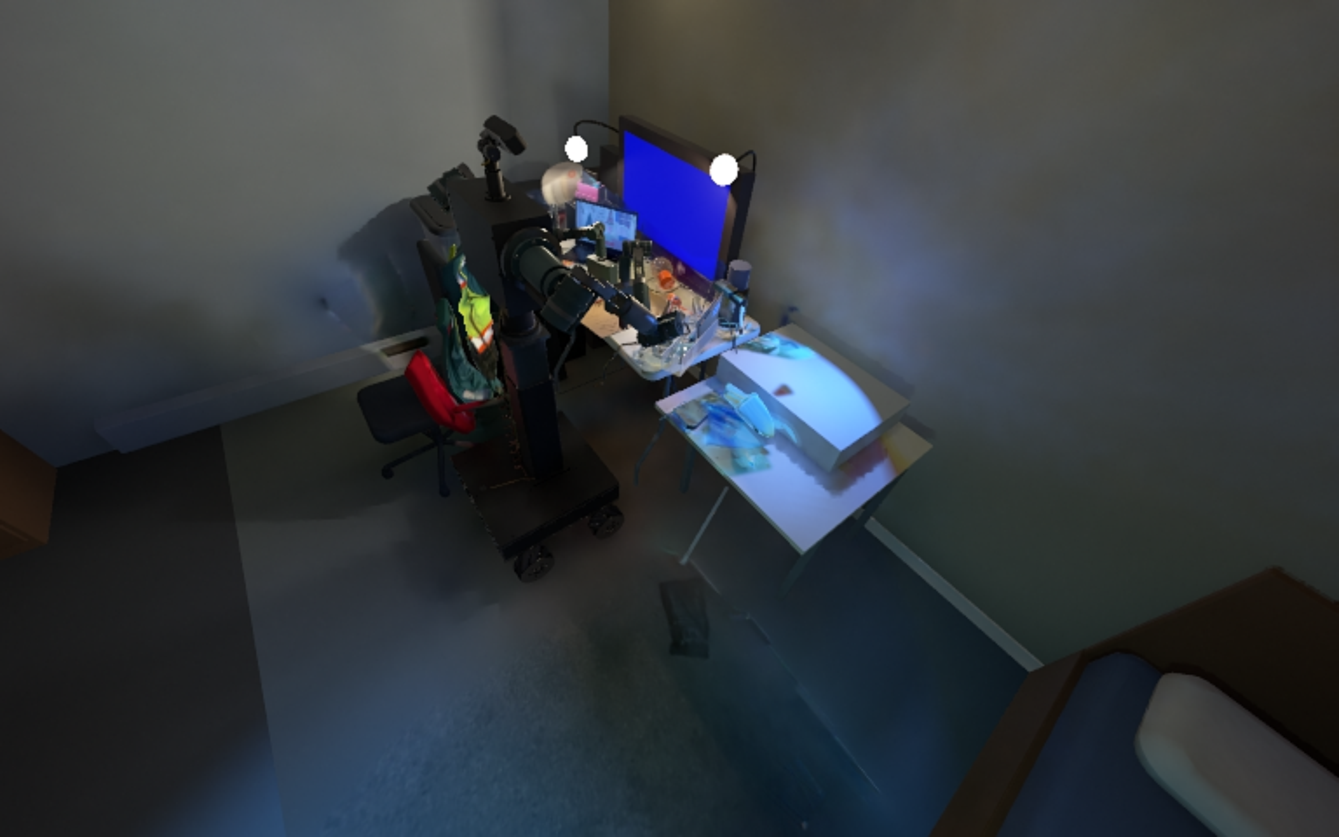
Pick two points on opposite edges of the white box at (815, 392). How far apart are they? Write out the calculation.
Actual size ≈ 61.5 cm
Edge pixels: (754, 340), (873, 440)
Size in the image = sqrt((873 - 754)^2 + (440 - 340)^2) = 155 px
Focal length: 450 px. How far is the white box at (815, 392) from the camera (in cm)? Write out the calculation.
Depth = focal length * actual size / size in the image = 450 * 61.5 / 155 = 178.5 cm
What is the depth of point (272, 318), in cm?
226.6
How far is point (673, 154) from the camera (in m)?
1.825
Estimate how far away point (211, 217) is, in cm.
191.1
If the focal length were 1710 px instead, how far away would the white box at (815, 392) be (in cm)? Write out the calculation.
Depth = focal length * actual size / size in the image = 1710 * 61.5 / 155 = 678.5 cm
